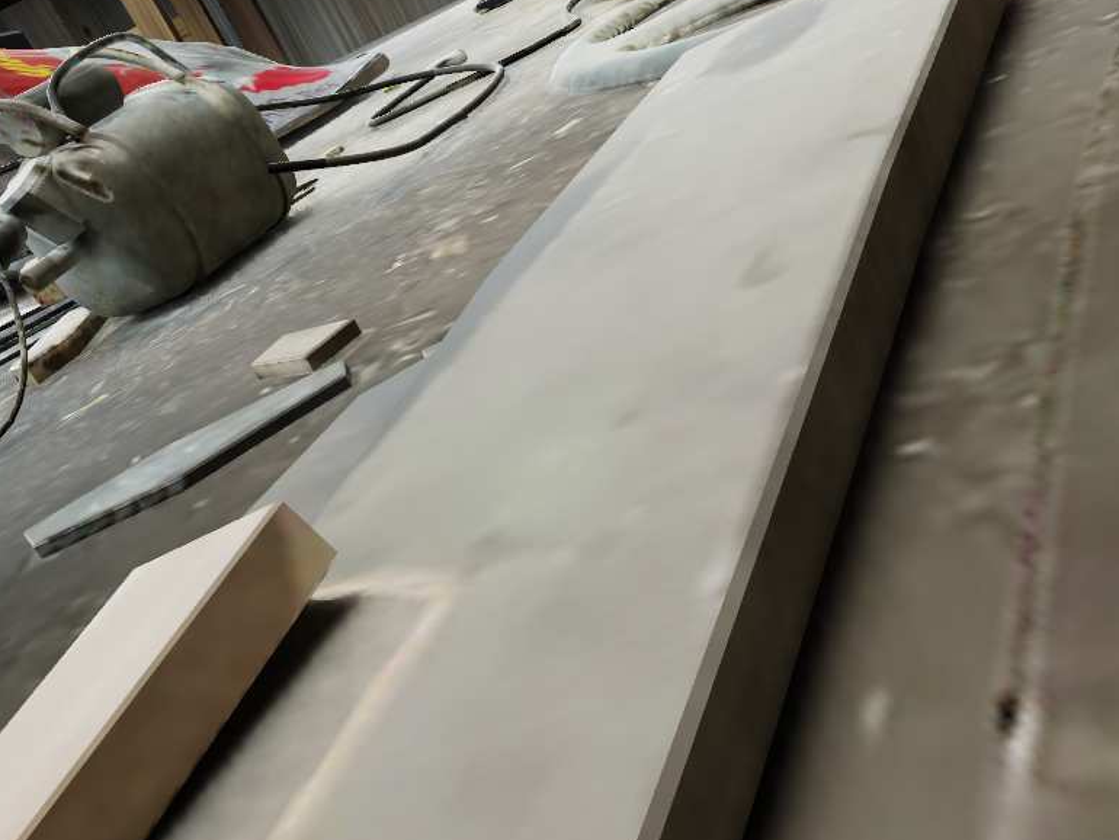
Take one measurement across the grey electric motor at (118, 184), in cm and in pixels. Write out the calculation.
Physical span ≈ 15.8 cm
Edge pixels: (59, 67), (177, 299)
Apparent span = √((177 - 59)² + (299 - 67)²) = 260 px
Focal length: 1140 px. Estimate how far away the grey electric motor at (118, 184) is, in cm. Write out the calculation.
Distance = focal length · physical span / apparent span = 1140 · 15.8 / 260 = 69.3 cm
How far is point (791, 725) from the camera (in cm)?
19.0
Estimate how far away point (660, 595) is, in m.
0.194
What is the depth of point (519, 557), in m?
0.228
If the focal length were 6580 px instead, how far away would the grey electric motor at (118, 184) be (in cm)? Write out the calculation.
Distance = focal length · physical span / apparent span = 6580 · 15.8 / 260 = 399.9 cm
